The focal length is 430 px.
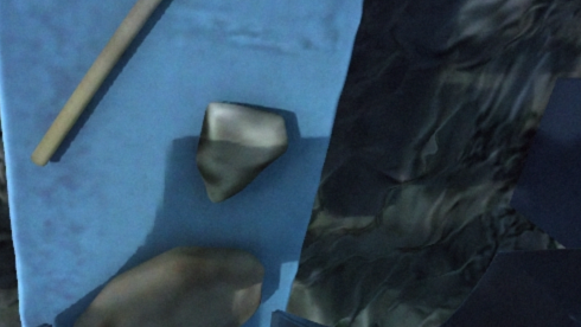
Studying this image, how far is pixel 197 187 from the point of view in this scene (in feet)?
0.440

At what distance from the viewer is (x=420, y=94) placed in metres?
0.374

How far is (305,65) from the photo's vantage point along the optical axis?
12.5cm

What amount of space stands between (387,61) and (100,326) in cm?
27.7

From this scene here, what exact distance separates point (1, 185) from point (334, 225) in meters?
0.286

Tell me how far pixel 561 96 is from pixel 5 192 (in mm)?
488

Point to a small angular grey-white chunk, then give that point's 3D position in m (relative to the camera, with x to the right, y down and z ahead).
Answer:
[227, 170], at (-0.020, 0.001, 0.124)

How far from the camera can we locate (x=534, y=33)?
0.399 meters

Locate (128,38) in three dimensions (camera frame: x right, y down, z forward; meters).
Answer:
(-0.040, -0.031, 0.096)

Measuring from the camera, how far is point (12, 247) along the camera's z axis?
1.098 ft

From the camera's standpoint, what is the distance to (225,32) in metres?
0.110

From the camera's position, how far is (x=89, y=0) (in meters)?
0.091

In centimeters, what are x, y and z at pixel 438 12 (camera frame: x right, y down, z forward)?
(10.6, -11.8, 34.3)

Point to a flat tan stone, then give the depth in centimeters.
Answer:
(182, 307), 14.2 centimeters

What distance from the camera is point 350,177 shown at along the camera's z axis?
16.81 inches
